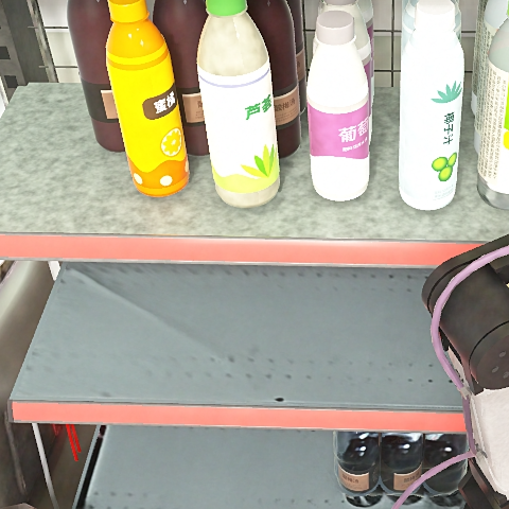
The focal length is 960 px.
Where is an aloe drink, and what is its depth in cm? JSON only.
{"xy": [238, 136], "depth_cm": 93.5}
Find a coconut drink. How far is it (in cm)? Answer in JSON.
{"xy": [435, 111], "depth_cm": 90.9}
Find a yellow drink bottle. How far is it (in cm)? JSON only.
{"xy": [160, 135], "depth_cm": 96.3}
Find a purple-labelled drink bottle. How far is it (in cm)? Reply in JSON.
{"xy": [336, 90], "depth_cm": 91.6}
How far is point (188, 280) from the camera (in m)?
1.322
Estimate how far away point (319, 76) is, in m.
0.915
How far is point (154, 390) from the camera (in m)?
1.181
